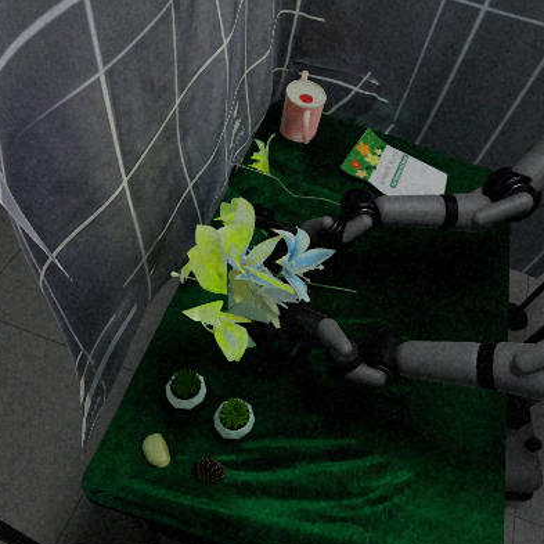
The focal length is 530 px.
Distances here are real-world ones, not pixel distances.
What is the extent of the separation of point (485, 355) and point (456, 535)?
0.343 m

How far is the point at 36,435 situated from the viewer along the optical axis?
156.8 centimetres

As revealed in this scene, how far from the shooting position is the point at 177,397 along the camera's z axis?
86.4 cm

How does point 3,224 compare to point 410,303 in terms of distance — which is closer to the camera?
point 410,303

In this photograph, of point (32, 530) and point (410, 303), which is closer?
point (410, 303)

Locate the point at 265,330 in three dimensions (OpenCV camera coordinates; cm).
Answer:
(-0.8, 8.8, 82.1)

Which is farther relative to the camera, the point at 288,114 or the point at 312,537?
the point at 288,114

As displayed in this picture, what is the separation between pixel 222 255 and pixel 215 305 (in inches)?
2.97

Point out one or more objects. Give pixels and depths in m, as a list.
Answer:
- plant food packet (414, 177): 1.246 m
- blue lily (294, 266): 0.790 m
- yellow lily (209, 259): 0.701 m
- potted succulent (226, 418): 0.844 m

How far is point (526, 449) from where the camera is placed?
150.2 centimetres

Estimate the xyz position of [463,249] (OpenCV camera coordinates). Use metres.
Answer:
(0.438, -0.051, 1.161)

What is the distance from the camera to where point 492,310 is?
107.9cm

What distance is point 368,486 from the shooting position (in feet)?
2.833

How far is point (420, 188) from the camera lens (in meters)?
1.231

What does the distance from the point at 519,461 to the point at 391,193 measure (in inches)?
35.08

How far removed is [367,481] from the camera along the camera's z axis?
86.8cm

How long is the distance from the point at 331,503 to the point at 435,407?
256 millimetres

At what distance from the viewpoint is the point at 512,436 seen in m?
1.517
